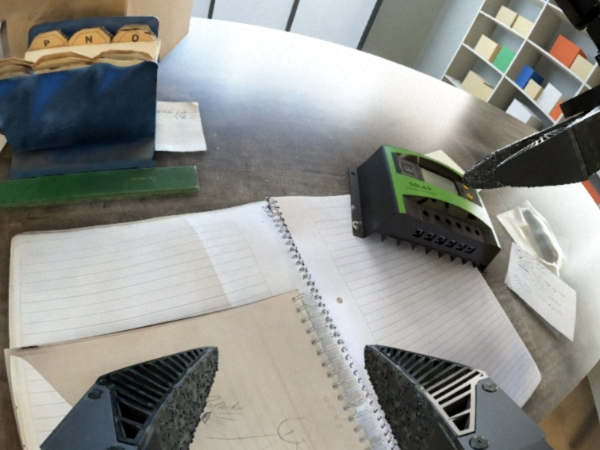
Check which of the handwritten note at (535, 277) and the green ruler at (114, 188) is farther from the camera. handwritten note
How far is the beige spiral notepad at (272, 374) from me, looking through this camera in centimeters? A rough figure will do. 18
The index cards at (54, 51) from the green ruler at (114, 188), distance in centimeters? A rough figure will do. 17
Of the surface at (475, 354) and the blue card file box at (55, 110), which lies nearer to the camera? blue card file box at (55, 110)
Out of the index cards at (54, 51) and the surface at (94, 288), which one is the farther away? index cards at (54, 51)
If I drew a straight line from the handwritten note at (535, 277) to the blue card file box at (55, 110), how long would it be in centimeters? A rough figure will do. 60
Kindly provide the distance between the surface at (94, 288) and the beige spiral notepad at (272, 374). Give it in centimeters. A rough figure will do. 13
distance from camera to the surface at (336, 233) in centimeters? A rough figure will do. 29
